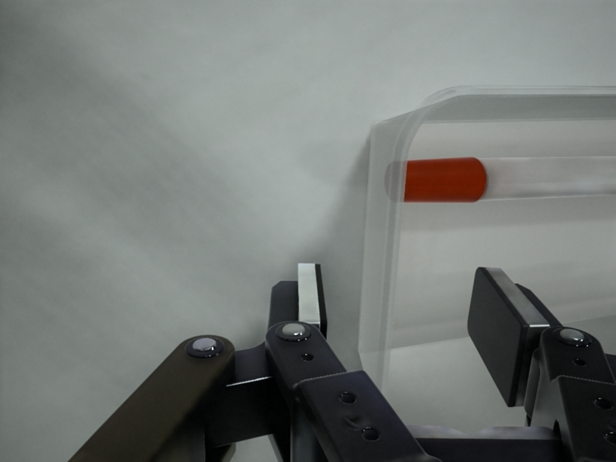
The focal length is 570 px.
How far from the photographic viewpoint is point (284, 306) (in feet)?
0.467

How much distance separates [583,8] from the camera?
0.202 m

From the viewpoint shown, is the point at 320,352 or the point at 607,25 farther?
the point at 607,25

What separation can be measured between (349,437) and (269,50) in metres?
0.123

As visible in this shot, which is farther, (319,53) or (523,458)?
(319,53)

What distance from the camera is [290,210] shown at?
0.189 meters

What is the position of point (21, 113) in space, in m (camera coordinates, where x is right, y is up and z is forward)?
(-0.078, 0.032, 0.154)

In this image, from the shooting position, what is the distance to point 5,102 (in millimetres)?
152

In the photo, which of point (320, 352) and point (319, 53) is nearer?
point (320, 352)

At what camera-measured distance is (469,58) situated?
194mm

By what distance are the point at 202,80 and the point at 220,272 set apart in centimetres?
6.2

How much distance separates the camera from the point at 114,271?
17.6 centimetres

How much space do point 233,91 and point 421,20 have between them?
66mm

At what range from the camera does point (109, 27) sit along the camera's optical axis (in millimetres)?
155

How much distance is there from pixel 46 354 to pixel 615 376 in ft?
0.515

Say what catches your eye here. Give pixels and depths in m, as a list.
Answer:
- red-capped clear cylinder (468, 184): 0.187 m

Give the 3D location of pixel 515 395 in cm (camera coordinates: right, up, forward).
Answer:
(4.9, -3.9, 13.4)

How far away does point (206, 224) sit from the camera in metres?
0.181
